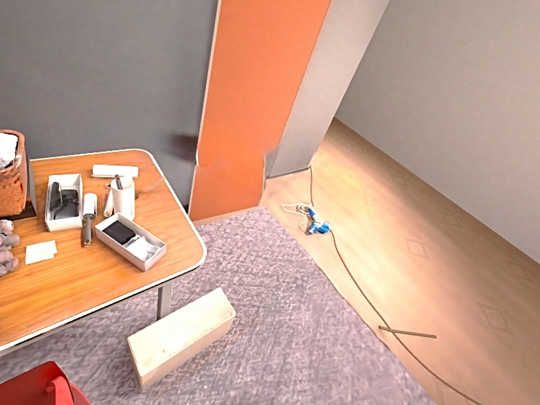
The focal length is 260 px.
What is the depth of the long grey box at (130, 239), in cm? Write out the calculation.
True size: about 23.4 cm
Edges: (104, 220), (158, 260)
Size in pixels = sqrt((158 - 104)^2 + (260 - 220)^2) = 67 px
Depth = focal length * true size / size in pixels = 260 * 23.4 / 67 = 90.8 cm
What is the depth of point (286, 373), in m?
1.38
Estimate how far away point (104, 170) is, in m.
1.09
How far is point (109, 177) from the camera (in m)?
1.10
